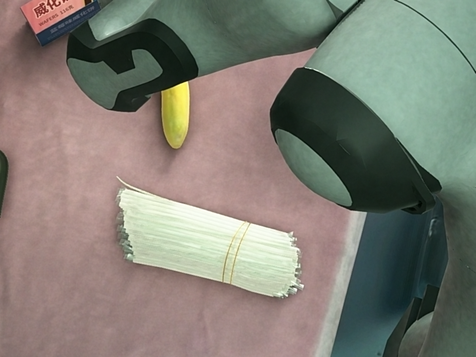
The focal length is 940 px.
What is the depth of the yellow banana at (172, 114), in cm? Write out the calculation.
Physical span ≈ 3.6 cm
Edge pixels: (161, 115), (188, 114)
Span in pixels = √((188 − 161)² + (115 − 114)²) = 27 px
Distance = focal length × physical span ÷ span in pixels = 940 × 3.6 ÷ 27 = 125.3 cm
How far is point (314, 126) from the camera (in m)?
0.551
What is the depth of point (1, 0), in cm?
135.9
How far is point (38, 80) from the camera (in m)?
1.316
